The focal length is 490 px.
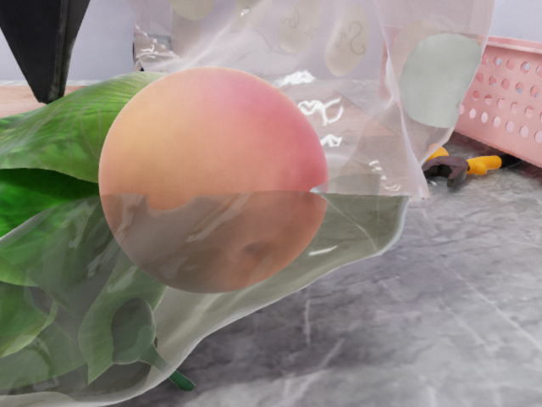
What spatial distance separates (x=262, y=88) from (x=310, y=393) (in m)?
0.11

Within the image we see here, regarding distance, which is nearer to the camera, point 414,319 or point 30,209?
point 30,209

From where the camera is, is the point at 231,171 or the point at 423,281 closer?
the point at 231,171

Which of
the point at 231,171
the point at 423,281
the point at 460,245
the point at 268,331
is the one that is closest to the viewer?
the point at 231,171

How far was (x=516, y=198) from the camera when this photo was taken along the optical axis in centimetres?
35.4

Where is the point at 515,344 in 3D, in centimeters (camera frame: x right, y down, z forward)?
(10.6, 6.1, 20.8)

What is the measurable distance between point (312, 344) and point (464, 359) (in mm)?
63

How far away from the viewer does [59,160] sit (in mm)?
167

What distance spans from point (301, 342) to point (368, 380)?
0.03 meters

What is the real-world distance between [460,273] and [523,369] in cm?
7.1

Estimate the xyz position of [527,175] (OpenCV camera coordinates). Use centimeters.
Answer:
(21.4, -2.4, 40.0)

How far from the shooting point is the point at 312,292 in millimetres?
239

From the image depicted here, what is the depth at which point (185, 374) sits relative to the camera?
18.8 centimetres

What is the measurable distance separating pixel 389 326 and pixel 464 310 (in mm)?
41

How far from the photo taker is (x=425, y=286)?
24.7 centimetres

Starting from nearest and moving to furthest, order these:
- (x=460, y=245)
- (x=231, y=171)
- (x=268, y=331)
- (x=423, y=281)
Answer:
(x=231, y=171) < (x=268, y=331) < (x=423, y=281) < (x=460, y=245)

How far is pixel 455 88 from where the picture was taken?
146 millimetres

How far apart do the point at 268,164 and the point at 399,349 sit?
11.2cm

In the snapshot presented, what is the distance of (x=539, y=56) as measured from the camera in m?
0.36

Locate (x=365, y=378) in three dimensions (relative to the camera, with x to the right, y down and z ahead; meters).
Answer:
(0.037, 0.068, 0.188)

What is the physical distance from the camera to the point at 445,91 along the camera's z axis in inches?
5.78

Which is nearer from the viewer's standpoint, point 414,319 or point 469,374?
point 469,374

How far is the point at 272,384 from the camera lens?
0.18 meters
